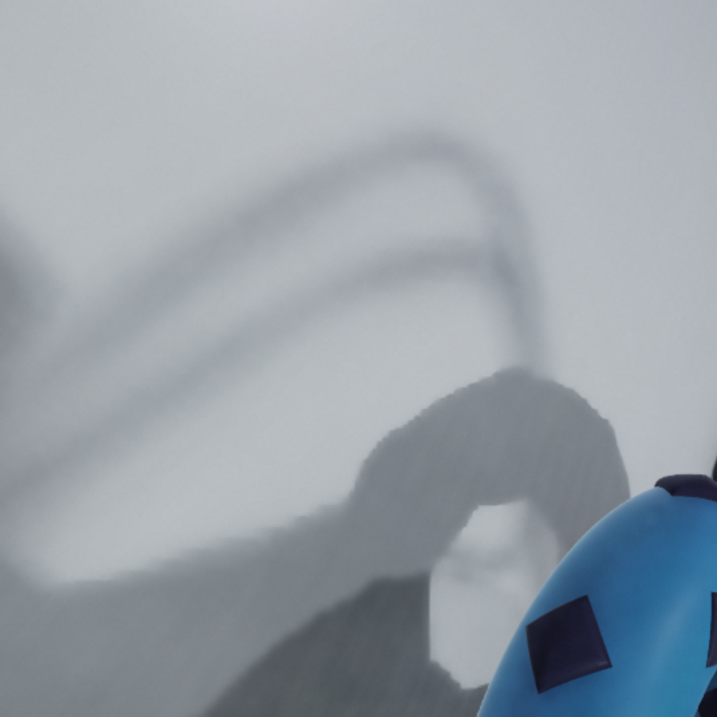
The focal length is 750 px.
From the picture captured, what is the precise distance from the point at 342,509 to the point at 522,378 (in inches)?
1.99

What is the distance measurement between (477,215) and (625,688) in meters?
0.099

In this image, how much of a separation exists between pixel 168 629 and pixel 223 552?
0.54 inches

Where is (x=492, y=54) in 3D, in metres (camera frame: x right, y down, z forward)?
(0.029, -0.066, 0.156)

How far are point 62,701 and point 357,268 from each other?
0.081 m

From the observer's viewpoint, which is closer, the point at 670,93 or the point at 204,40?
the point at 204,40

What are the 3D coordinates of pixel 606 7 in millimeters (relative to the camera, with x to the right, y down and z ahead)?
(61, -87, 171)

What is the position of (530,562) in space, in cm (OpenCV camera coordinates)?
(4.2, 4.9, 18.0)

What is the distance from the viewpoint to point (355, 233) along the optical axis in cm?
14.5

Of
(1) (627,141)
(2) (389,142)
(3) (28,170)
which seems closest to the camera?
(3) (28,170)

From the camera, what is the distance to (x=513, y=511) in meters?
0.175

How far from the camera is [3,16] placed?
0.115m

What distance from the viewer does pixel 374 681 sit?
0.160 m

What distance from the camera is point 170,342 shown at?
0.131 m

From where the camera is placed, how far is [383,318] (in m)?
0.151

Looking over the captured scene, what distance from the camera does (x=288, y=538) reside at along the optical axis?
14.7cm

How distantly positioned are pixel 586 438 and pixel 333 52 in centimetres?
10.9

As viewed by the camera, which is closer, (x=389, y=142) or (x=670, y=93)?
(x=389, y=142)

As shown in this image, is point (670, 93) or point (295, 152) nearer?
point (295, 152)

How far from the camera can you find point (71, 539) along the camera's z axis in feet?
0.422

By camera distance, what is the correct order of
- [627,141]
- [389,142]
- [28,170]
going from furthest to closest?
[627,141] → [389,142] → [28,170]

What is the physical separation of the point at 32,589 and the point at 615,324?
13.3 centimetres

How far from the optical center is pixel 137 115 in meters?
0.124
